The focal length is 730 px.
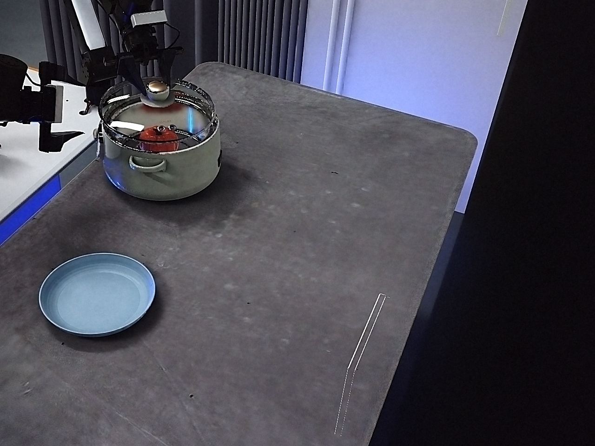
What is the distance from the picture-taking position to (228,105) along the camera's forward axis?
183.0 cm

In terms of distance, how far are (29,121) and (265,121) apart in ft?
2.04

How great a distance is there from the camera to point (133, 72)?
144.8cm

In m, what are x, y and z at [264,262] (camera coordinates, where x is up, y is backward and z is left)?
(-0.076, -1.399, 0.064)

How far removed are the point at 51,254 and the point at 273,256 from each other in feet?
1.37

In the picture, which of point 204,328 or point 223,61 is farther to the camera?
point 223,61

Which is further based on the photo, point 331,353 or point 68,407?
point 331,353

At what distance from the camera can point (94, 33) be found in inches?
66.19

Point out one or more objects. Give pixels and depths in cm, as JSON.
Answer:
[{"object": "blue plate", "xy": [82, 305], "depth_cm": 127.0}, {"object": "clear glass lid", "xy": [181, 121], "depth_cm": 144.3}]

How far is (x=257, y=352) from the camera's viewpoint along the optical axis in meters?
1.23

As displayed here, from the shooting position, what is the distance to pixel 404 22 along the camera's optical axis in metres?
2.44

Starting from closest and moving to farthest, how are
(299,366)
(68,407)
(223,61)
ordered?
(68,407)
(299,366)
(223,61)

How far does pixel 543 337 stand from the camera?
2340 millimetres

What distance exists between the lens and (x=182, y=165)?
1.45m

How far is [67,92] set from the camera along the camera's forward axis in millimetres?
1800

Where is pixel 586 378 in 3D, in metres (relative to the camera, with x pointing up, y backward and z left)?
(-0.475, -2.225, -0.884)

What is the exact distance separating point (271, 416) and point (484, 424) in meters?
1.12

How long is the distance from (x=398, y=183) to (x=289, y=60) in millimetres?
1186
